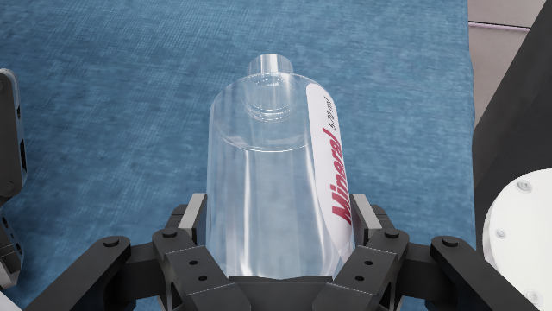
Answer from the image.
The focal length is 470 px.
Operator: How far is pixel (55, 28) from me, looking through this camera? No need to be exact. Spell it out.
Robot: Thirty-eight centimetres.
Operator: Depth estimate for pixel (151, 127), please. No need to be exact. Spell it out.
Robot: Thirty-two centimetres.
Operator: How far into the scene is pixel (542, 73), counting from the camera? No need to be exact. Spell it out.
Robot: Fifty-seven centimetres.
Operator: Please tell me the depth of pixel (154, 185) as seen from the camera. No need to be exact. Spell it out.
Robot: Thirty centimetres.
